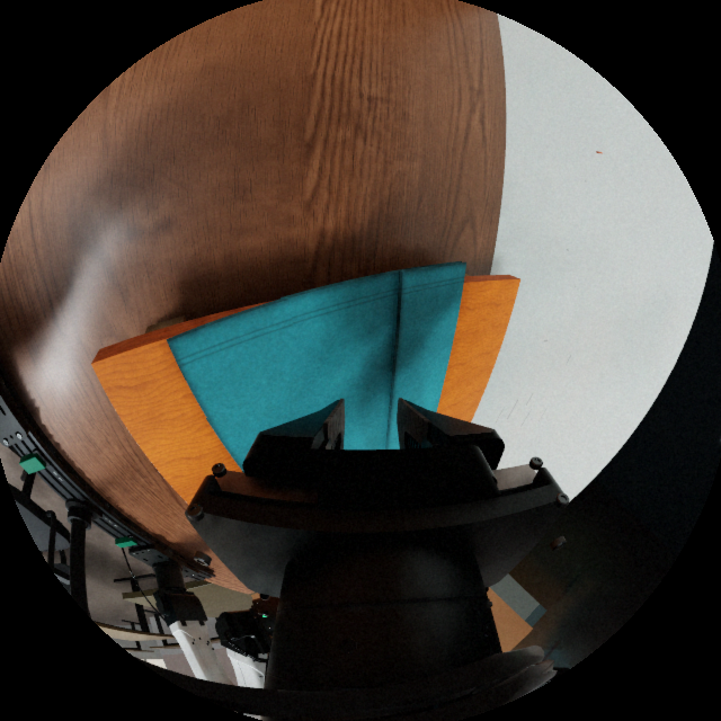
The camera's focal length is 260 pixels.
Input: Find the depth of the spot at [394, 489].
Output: 54 millimetres.
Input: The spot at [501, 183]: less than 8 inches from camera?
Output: No.
